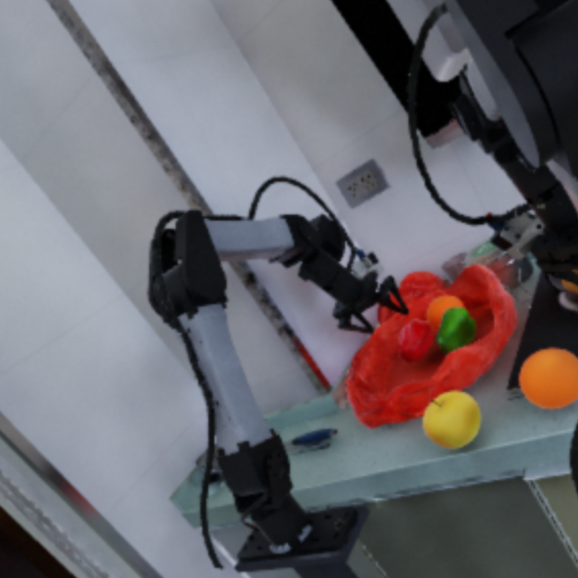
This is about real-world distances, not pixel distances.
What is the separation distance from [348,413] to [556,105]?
2.712 ft

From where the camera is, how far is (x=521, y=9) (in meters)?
0.274

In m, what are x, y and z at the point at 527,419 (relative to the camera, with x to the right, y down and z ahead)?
(0.312, 0.171, 0.652)

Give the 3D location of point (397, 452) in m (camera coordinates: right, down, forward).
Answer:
(0.165, 0.251, 0.778)

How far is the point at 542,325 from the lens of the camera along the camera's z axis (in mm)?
832

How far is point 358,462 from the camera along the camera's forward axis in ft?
2.698

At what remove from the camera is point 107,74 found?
38.12 inches

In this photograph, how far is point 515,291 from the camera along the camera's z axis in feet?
3.463

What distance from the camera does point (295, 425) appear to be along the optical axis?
3.688 ft

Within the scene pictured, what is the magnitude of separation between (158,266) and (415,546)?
0.586 m

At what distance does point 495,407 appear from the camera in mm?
724

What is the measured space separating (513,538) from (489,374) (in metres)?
0.252

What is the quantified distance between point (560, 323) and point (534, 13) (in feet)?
2.105

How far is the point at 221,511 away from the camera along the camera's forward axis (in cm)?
100.4

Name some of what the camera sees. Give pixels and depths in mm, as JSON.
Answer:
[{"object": "cabinet door", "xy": [491, 564], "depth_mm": 755}, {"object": "toy orange", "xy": [558, 389], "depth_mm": 601}, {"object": "red toy pepper", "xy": [421, 335], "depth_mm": 1010}, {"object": "green toy pepper", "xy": [456, 323], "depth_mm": 931}, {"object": "yellow toy apple", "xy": [448, 425], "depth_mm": 658}]
